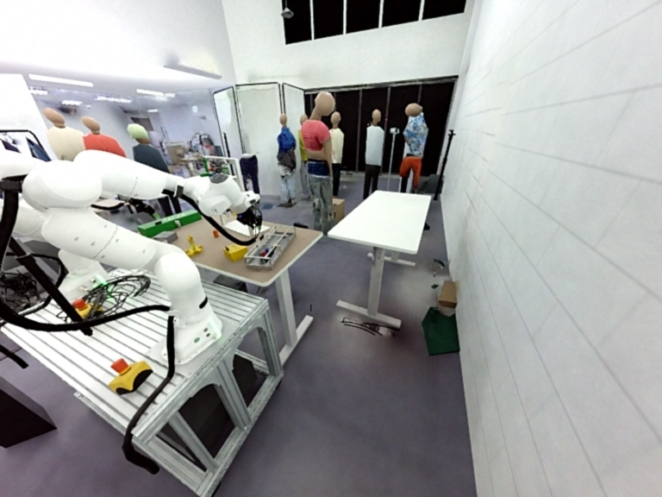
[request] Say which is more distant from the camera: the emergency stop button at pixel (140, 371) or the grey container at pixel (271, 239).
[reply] Looks like the grey container.
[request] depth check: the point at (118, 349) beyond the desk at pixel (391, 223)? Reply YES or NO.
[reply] NO
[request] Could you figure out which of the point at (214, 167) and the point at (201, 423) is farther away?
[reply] My answer is the point at (214, 167).
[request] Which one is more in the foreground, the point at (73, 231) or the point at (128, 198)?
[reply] The point at (73, 231), it seems.
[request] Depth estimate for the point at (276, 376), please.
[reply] About 52.3 inches.
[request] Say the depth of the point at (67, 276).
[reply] Depth: 42.2 inches.
